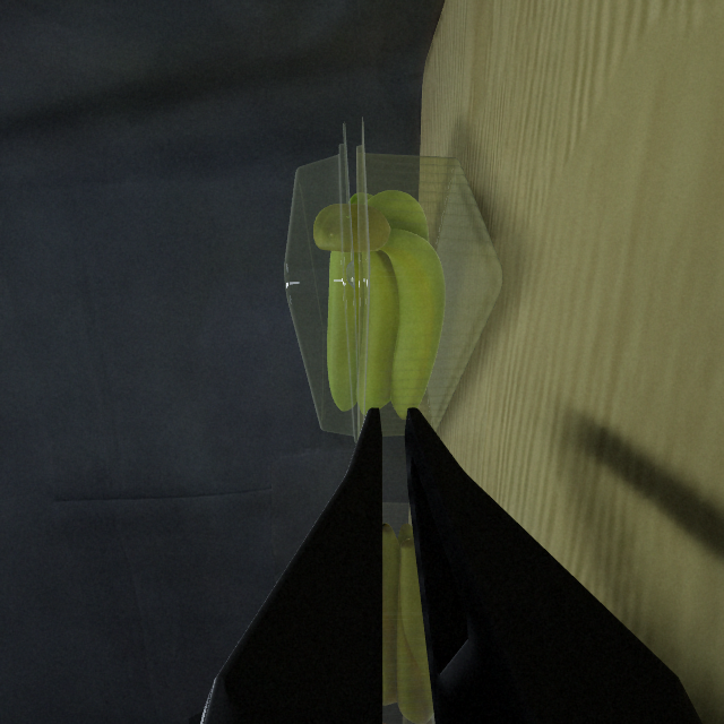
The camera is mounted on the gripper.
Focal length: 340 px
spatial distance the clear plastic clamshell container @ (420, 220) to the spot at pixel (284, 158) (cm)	26.6
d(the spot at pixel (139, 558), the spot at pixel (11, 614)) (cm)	22.9
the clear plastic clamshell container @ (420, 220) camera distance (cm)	16.7
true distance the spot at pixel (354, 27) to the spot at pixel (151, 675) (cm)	85.4
